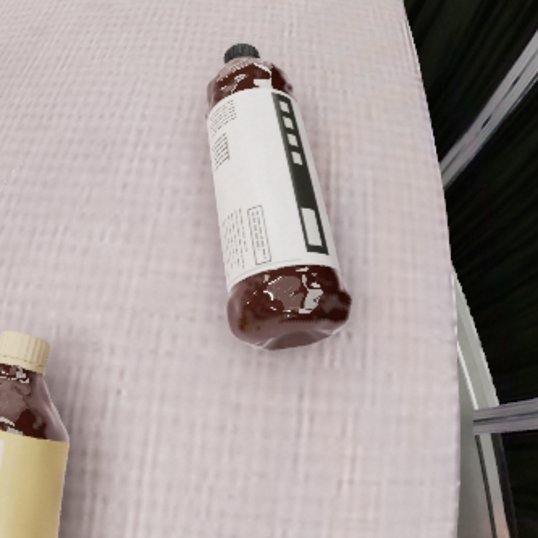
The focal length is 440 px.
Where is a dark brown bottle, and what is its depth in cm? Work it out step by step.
Location: (267, 191)
Endpoints: (216, 207), (323, 196)
Size in the image = √((323 - 216)² + (207 - 196)²) = 108 px
Real size ≈ 5.4 cm
Depth = focal length × real size / size in the image = 440 × 5.4 / 108 = 22.0 cm
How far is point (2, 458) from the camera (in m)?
0.15
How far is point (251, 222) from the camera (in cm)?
20.2
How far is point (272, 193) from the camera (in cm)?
20.3
